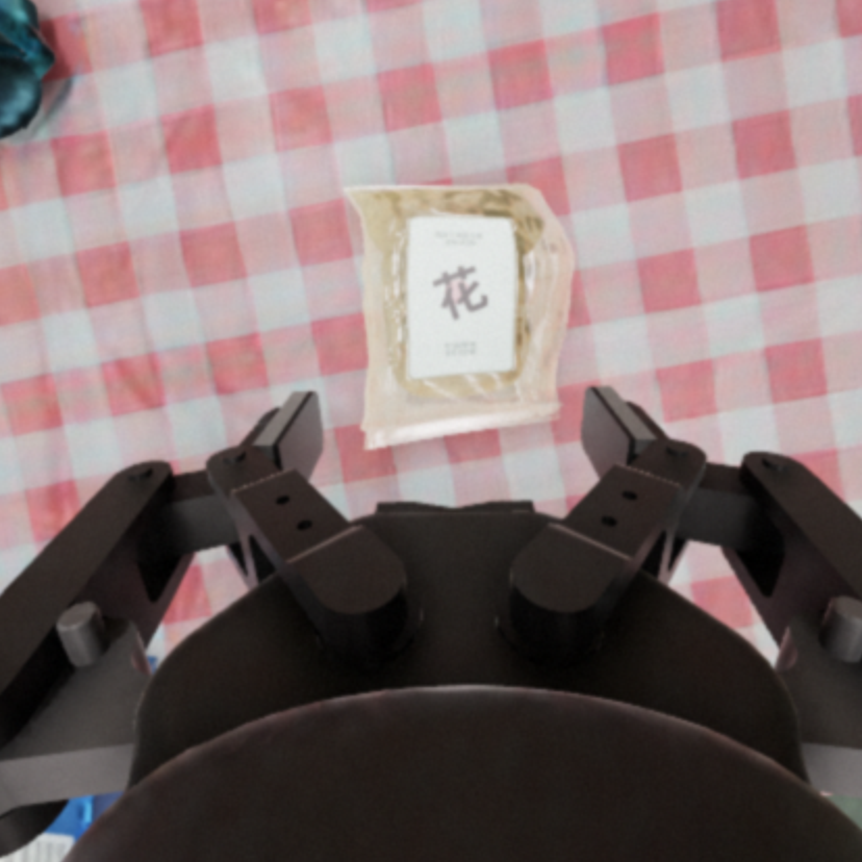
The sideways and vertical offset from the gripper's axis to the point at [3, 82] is 22 centimetres to the left and 12 centimetres up.
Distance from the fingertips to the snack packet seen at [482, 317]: 6 centimetres.
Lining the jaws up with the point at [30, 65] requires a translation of 21 centimetres to the left and 13 centimetres up.
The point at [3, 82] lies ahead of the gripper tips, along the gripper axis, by 12 centimetres.
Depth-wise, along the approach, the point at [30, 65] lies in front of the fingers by 13 centimetres.
